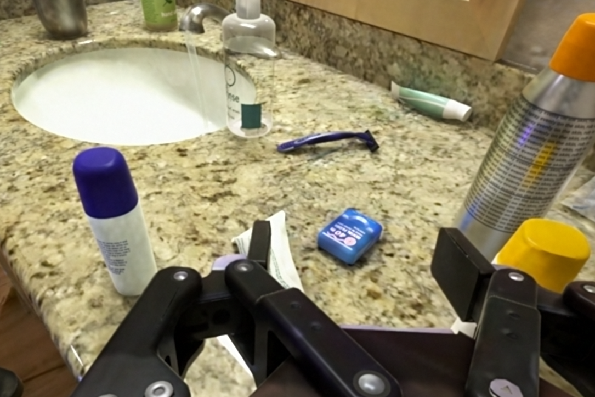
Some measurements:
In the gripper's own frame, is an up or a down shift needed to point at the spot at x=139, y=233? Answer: The gripper should go down.
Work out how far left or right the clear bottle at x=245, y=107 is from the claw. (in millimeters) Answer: Best guess: 78mm to the left.
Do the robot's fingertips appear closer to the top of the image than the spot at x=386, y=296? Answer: Yes.
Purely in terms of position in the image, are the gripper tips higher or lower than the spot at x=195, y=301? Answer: In the image, the gripper tips appear higher than the spot at x=195, y=301.
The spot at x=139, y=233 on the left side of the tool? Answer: Yes
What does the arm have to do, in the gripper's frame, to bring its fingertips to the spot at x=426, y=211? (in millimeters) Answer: Shift 114mm to the right, 74mm down and 215mm forward.
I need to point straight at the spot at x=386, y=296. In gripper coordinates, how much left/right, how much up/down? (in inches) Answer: It's 2.2in to the right and 4.2in down.
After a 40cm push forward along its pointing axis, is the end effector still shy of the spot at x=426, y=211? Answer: No
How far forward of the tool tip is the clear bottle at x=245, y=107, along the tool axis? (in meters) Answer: Something like 0.322m.
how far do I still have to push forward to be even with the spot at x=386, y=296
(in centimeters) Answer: Around 10.9cm to go.
